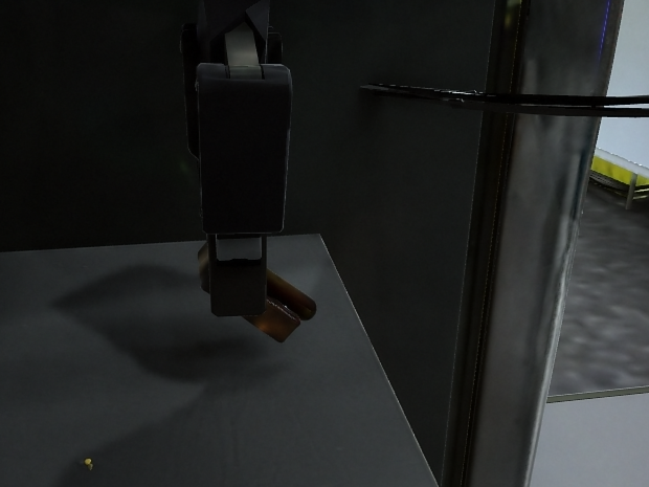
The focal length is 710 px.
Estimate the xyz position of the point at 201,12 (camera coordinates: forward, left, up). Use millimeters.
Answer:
(233, 40, 76)

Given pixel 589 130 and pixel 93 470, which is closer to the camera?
pixel 93 470

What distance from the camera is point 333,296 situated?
1.229 ft

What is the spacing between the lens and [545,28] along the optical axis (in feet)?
1.406

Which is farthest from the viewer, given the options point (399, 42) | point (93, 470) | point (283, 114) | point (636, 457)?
point (636, 457)

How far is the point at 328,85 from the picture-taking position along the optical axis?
0.420 m

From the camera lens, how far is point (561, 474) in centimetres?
147.6

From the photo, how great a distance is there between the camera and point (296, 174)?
439mm

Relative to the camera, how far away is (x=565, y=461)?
1.515m

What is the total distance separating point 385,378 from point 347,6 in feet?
0.710

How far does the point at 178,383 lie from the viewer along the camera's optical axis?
0.981 feet

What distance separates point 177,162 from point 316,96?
92 mm

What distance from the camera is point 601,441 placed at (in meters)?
1.579

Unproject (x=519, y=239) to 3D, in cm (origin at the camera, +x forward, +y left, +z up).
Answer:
(48.7, -13.5, 0.3)

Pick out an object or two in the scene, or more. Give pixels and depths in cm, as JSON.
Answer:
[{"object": "grey vertical panel", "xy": [543, 242], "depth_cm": 49.2}]

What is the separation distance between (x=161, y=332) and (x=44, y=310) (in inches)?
2.62

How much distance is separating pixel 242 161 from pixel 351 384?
0.407 ft

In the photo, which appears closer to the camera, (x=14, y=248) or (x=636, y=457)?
(x=14, y=248)
